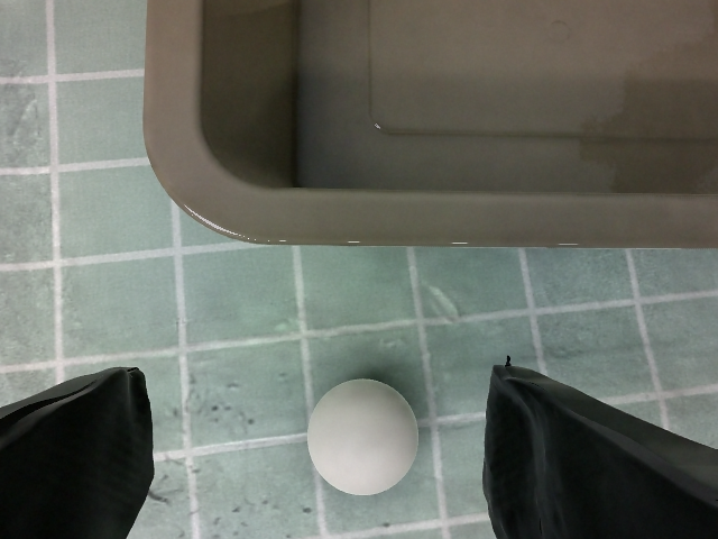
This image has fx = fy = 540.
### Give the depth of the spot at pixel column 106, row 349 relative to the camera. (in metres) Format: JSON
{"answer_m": 0.214}

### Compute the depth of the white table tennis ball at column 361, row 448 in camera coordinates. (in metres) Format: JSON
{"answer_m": 0.178}

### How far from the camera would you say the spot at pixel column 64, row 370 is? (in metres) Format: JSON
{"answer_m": 0.213}

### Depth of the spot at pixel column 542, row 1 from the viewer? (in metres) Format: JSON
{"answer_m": 0.248}

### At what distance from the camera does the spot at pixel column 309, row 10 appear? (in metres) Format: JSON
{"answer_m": 0.241}

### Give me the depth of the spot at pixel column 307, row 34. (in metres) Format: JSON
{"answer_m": 0.239}

